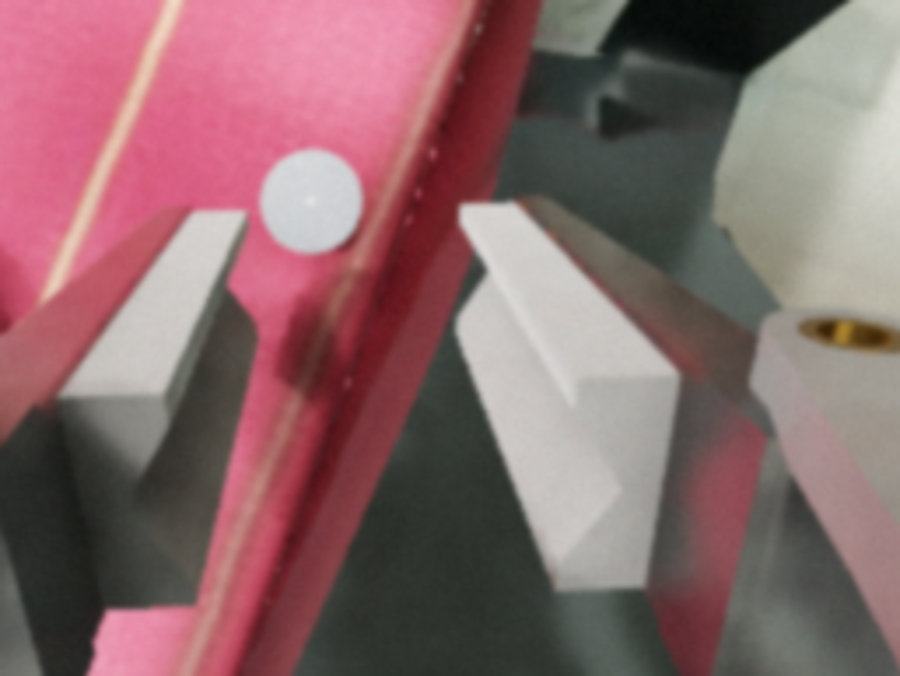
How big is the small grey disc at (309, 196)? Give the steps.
Real size ≈ 1.6 cm
Opposite edges: (309, 151), (309, 251)
Size in pixels = 251 - 151 = 100 px
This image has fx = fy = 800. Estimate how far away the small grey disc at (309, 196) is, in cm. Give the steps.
Distance from the camera = focal length × real size / size in pixels = 800 × 1.6 / 100 = 12.8 cm
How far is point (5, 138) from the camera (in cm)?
13.6
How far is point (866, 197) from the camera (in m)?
0.727
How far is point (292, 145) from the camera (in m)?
0.131
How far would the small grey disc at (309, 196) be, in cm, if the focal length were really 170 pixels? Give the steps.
Distance from the camera = focal length × real size / size in pixels = 170 × 1.6 / 100 = 2.7 cm
